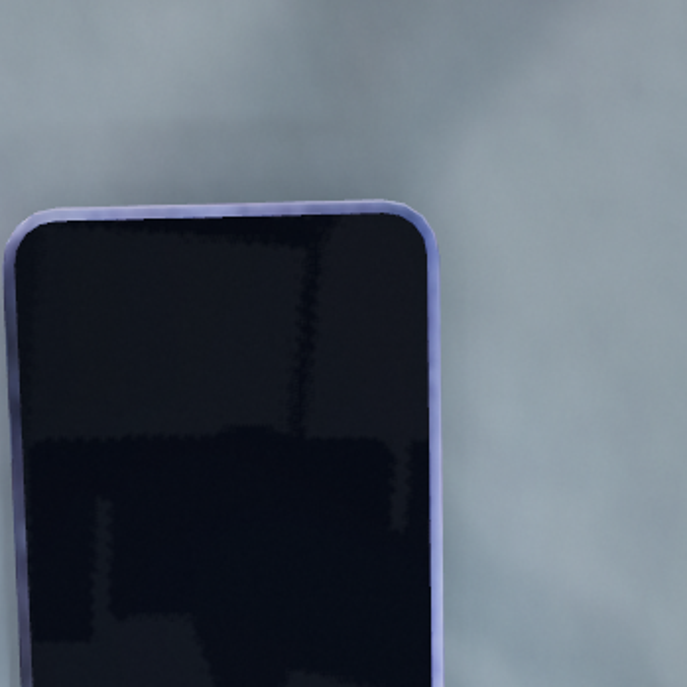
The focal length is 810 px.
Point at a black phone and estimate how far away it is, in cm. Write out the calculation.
Position in the image: (182, 554)
Endpoints: (16, 557), (442, 552)
Apparent span = √((442 − 16)² + (557 − 552)²) = 426 px
Actual span ≈ 7.6 cm
Depth = focal length × actual span ÷ apparent span = 810 × 7.6 ÷ 426 = 14.5 cm
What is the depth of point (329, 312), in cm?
14.2
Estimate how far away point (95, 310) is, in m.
0.142
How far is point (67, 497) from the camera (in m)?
0.144
